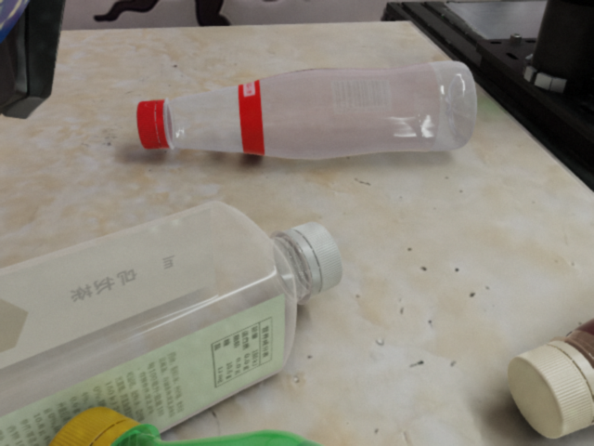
Q: pixel column 421, row 339 vs the clear plastic bottle at column 446, row 93, which is further away
Answer in JSON.
A: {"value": "clear plastic bottle at column 446, row 93"}
Q: Of pixel column 100, row 413 and pixel column 523, row 209, which has the smaller depth? Answer in JSON.
A: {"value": "pixel column 100, row 413"}
Q: Identify whichever of pixel column 560, row 63 and pixel column 306, row 216 lies farther from the camera. Answer in JSON.
A: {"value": "pixel column 560, row 63"}
Q: From this vantage point, how far off is pixel column 354, row 237? I need it in millimetres. Answer in JSON.
A: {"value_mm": 282}
Q: If you stretched a string from pixel column 421, row 339 straight to the clear plastic bottle at column 446, row 93, how long would it be? I need it in millimetres. Answer in JSON.
A: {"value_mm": 157}
Q: Can you measure pixel column 306, row 216 to pixel column 17, row 198? I need it in millimetres. Answer in JSON.
A: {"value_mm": 165}
Q: Based on this photo, what's the distance between pixel column 560, row 63 and pixel column 523, row 209? I need it in millimetres. Answer in JSON.
A: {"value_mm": 143}
